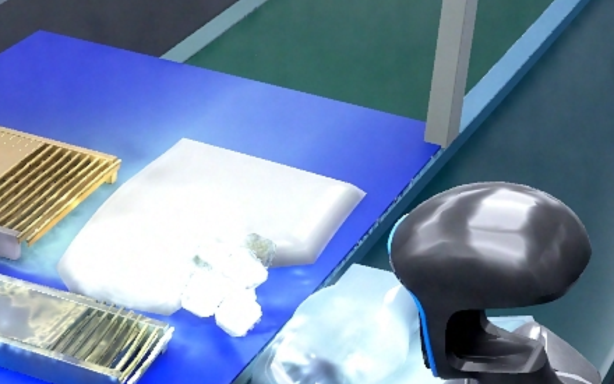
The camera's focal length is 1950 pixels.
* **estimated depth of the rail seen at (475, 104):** 2.90 m
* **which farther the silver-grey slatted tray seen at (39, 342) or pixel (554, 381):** the silver-grey slatted tray seen at (39, 342)
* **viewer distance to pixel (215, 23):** 3.10 m
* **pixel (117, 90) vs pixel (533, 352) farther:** pixel (117, 90)
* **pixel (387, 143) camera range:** 2.73 m
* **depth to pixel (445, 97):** 2.71 m
